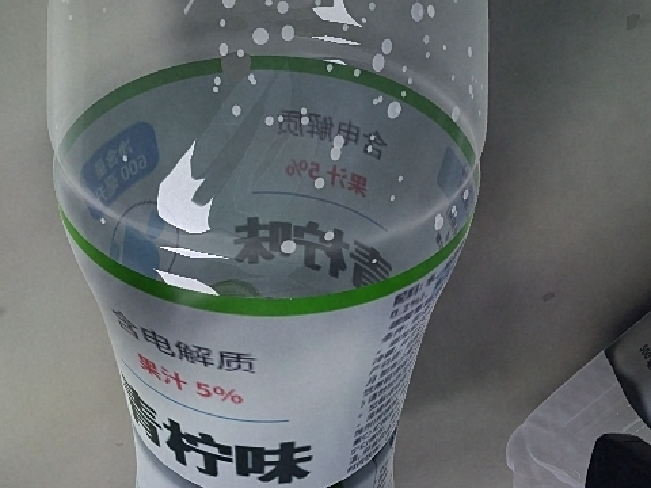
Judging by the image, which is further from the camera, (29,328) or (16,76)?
(29,328)

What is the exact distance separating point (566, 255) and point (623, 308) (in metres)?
0.038

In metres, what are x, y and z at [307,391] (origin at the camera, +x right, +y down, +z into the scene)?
(-0.003, 0.022, 0.114)

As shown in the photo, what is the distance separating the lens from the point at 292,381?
11.1 centimetres

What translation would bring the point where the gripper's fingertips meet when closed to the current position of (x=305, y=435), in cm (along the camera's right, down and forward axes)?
(0.3, -0.7, 0.3)

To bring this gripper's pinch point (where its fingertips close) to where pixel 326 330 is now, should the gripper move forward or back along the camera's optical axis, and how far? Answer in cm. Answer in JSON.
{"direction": "back", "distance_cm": 1.8}

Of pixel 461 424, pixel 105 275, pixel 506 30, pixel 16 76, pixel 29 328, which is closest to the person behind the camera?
pixel 105 275

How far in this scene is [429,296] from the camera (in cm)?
11.2

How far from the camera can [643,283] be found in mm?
229

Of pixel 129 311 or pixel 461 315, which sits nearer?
pixel 129 311

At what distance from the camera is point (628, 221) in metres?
0.208

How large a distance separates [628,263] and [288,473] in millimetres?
135

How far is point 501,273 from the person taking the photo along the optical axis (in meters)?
0.209

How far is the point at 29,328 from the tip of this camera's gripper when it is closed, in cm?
9.0

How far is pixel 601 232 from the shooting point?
20.8cm

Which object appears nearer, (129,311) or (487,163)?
(129,311)

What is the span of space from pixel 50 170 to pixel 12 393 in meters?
0.072

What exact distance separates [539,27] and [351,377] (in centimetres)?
9.0

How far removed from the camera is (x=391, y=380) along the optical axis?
127 mm

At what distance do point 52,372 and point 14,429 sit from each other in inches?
0.99

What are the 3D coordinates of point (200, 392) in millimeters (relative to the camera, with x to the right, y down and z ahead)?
(-20, 23, 115)

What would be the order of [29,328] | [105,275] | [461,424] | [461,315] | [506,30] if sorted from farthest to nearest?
1. [461,424]
2. [461,315]
3. [29,328]
4. [506,30]
5. [105,275]

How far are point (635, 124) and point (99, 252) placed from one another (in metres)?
0.139

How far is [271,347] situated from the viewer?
0.103m

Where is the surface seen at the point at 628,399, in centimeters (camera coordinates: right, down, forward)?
(8.4, 4.3, 21.0)

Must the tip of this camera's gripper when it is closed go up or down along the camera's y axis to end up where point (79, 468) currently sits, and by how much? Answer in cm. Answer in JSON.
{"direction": "down", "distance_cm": 2.8}

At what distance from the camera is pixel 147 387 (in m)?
0.123
